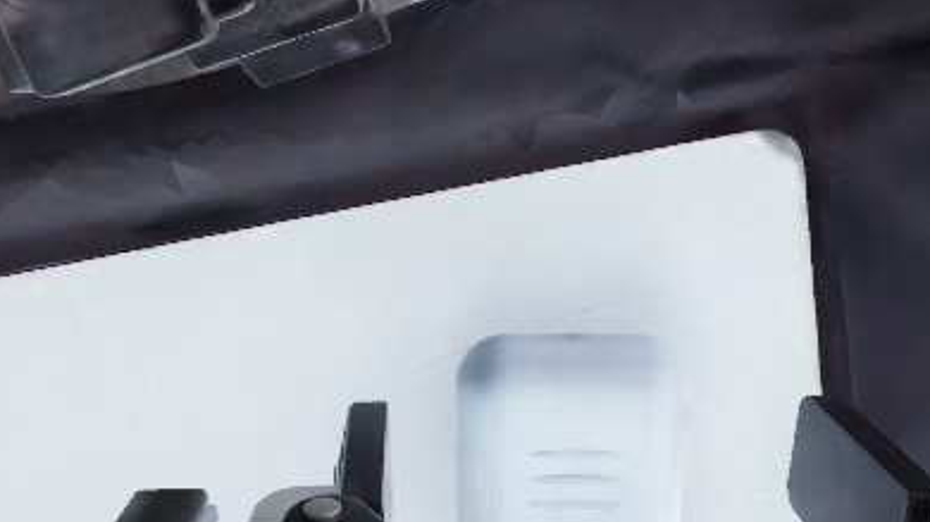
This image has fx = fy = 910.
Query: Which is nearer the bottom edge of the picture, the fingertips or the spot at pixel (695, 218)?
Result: The fingertips are nearer the bottom of the picture than the spot at pixel (695, 218).
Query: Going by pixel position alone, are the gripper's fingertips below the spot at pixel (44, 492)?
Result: No.
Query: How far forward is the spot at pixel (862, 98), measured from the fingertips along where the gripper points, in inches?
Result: About 0.3 inches, forward only.
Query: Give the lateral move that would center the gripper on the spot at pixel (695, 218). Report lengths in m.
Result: Around 0.020 meters right.
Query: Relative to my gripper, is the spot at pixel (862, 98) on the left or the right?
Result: From what I can see, right.
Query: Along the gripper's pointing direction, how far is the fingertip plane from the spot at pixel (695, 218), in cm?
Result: 1.2 centimeters in the pointing direction.
